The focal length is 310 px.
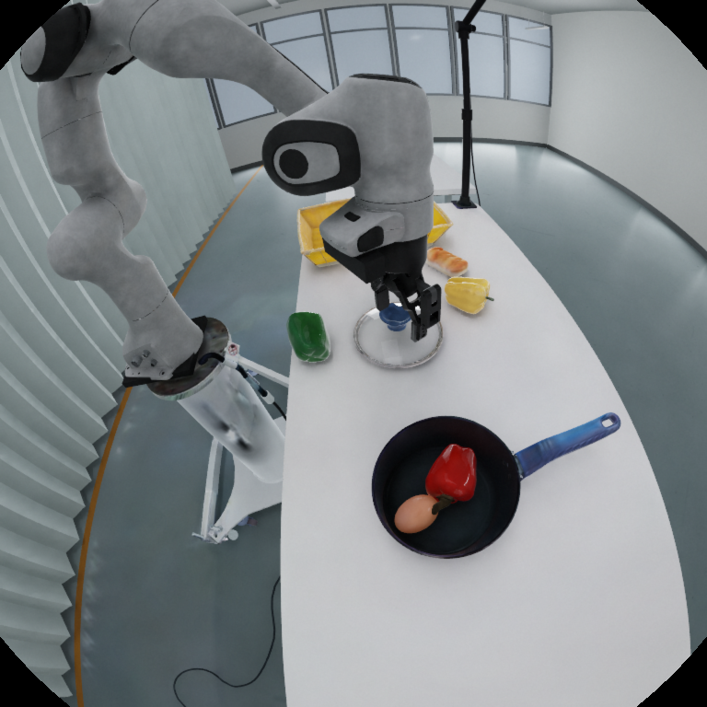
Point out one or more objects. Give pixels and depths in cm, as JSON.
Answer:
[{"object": "brown egg", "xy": [418, 519], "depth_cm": 32.8}, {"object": "red bell pepper", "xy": [446, 471], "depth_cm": 34.1}, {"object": "yellow bell pepper", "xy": [468, 298], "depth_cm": 56.1}, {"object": "green bell pepper", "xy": [314, 344], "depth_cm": 52.3}, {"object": "orange brown bread roll", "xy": [446, 265], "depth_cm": 67.2}]

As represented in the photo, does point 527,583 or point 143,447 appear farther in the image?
point 143,447

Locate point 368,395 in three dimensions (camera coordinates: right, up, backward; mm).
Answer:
(25, -69, -507)

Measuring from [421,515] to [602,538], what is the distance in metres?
0.285

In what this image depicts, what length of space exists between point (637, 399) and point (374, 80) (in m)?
1.776

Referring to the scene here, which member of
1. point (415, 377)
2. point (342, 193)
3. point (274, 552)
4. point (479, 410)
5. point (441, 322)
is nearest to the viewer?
point (479, 410)

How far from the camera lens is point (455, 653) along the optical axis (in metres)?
0.238

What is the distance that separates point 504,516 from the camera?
297 mm

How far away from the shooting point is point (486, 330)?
1.858ft

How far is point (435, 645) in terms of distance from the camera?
250 mm

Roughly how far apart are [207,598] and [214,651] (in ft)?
0.744

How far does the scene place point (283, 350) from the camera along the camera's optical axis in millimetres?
1646

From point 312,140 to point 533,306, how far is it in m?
0.564

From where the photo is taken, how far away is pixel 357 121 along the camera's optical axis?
0.745ft

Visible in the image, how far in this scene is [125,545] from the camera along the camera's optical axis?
97.8 centimetres

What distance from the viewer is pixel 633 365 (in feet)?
4.099

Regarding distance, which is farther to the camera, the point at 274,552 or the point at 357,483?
the point at 274,552

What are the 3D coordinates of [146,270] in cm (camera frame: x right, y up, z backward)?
(-37.9, 15.3, -47.1)
